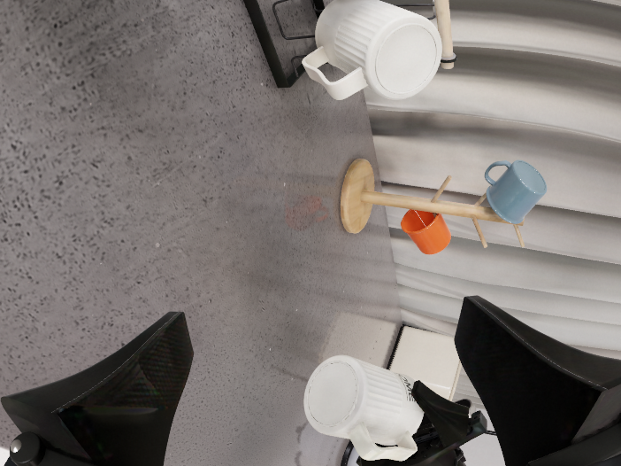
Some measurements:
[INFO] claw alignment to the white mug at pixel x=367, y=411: 3.4 cm right and 15.5 cm down
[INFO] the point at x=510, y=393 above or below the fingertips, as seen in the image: below
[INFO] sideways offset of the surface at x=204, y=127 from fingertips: 9.6 cm left
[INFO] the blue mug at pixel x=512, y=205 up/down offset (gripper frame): 4.6 cm down
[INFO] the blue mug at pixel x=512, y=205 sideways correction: 26.7 cm right
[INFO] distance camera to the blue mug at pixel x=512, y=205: 42.8 cm
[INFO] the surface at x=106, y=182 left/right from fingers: 14.4 cm left
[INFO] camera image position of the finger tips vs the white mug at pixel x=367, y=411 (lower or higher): higher
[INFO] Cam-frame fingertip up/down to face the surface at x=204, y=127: up
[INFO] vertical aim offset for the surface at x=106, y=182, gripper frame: 3.6 cm up
